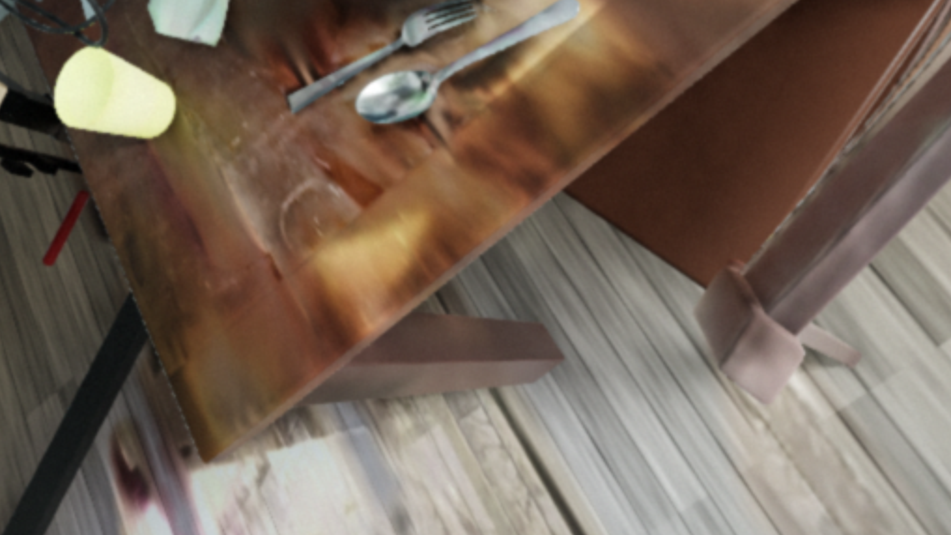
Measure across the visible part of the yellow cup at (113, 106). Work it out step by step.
Real span ~ 6.8 cm
Edges: (109, 132), (121, 60)
Apparent span = sqrt((121 - 109)**2 + (132 - 60)**2) = 73 px
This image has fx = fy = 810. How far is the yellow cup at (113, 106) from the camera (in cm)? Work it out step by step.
Depth = focal length * real span / apparent span = 810 * 6.8 / 73 = 75.5 cm
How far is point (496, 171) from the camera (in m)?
0.645
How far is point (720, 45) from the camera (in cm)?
59.3
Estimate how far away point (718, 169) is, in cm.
87.0
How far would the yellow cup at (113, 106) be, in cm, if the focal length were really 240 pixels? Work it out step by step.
Depth = focal length * real span / apparent span = 240 * 6.8 / 73 = 22.4 cm
